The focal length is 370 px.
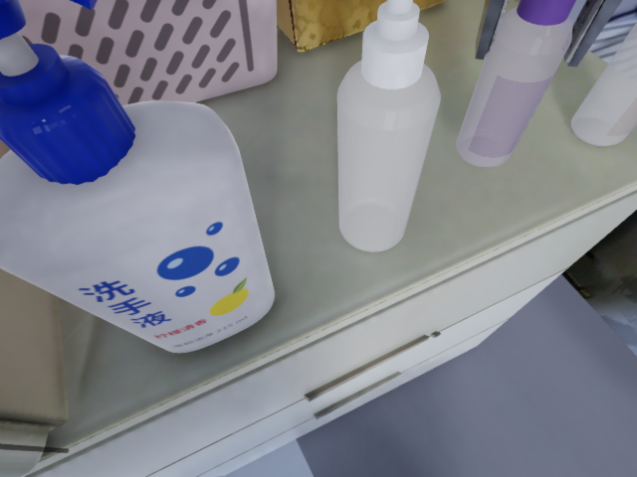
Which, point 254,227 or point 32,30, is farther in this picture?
point 32,30

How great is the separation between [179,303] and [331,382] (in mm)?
254

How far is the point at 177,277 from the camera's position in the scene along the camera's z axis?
14.5 cm

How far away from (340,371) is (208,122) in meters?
0.29

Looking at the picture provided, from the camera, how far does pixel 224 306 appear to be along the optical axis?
0.18 metres

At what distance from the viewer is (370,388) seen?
51.8cm

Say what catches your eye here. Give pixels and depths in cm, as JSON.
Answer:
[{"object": "small translucent spray bottle", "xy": [519, 54], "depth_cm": 18.6}, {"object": "tall translucent bottle", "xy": [389, 174], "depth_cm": 17.6}, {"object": "large white soap bottle", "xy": [123, 251], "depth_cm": 12.1}, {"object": "nightstand drawer", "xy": [301, 411], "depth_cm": 45.4}]

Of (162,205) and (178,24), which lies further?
(178,24)

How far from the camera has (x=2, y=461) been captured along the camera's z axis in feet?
0.55

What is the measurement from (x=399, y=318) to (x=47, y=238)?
0.787 feet

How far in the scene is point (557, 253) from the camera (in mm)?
354

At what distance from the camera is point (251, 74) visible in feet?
1.09

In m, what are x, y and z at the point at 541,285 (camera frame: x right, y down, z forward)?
(0.289, 0.061, 0.476)

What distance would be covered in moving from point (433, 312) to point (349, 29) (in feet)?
0.94

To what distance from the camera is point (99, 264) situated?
4.74 inches

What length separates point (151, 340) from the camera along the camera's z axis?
0.613 ft

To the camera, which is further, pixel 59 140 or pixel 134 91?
pixel 134 91

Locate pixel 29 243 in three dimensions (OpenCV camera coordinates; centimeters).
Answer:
(-8.5, 0.2, 10.8)
